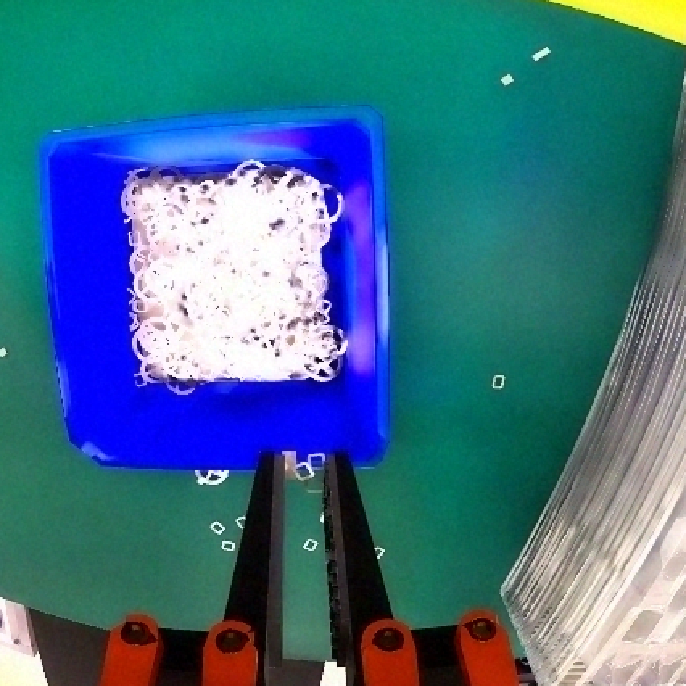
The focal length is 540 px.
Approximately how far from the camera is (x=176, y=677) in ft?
0.292

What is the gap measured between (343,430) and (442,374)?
0.056 meters

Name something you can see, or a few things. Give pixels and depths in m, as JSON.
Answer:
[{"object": "blue bin", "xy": [73, 179], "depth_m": 0.168}]

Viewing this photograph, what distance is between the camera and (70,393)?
0.566 ft

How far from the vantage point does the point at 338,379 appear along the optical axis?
9.32 inches

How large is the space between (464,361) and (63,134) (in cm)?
18.9

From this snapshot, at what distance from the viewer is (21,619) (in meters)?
0.724

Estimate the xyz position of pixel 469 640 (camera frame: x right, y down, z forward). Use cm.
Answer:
(2.6, 5.9, 9.4)

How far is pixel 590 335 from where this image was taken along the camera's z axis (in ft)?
0.791

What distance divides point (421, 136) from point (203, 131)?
0.100m

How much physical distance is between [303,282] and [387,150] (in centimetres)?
6.7

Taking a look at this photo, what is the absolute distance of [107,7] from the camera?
0.631ft

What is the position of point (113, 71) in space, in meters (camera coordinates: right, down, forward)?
(-0.101, -0.120, 0.201)

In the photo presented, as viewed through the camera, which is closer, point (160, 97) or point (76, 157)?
point (76, 157)

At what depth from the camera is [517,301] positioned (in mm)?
235

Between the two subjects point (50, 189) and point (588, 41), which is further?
point (588, 41)

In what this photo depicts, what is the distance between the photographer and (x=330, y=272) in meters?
0.225
